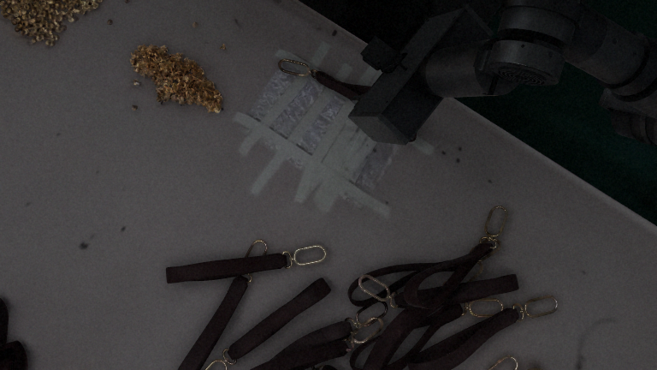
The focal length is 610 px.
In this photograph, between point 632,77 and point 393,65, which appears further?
point 393,65

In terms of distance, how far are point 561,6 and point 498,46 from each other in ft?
0.172

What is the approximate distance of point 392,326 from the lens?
2.438 feet

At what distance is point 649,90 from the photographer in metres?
0.537

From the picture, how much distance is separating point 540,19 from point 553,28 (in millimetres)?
12

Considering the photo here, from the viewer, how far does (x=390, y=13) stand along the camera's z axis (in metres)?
1.448

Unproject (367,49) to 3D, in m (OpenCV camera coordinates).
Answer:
(0.043, -0.150, 0.678)

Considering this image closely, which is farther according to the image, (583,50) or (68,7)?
(68,7)

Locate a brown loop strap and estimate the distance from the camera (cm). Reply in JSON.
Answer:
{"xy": [358, 89], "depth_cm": 82.9}

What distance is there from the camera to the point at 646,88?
54.0cm

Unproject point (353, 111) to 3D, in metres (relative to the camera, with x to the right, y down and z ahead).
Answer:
(0.028, -0.080, 0.672)

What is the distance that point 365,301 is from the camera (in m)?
0.780

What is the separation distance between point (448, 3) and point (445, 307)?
1151mm

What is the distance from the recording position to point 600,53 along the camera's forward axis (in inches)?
19.54

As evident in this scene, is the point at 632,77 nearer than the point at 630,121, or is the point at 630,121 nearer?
the point at 632,77

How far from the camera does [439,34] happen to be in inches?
24.54

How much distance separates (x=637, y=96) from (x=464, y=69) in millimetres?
161

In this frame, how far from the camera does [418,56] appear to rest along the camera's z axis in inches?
24.73
